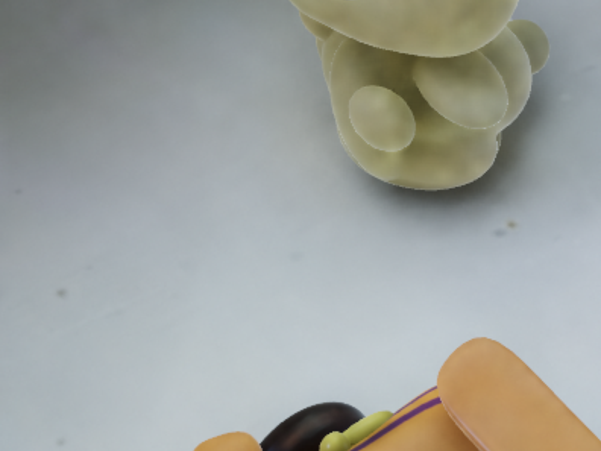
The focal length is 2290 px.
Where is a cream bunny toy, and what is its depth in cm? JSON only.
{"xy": [395, 40], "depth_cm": 49.0}
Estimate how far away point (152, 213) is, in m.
0.544
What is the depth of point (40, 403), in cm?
51.2
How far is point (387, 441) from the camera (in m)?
0.450
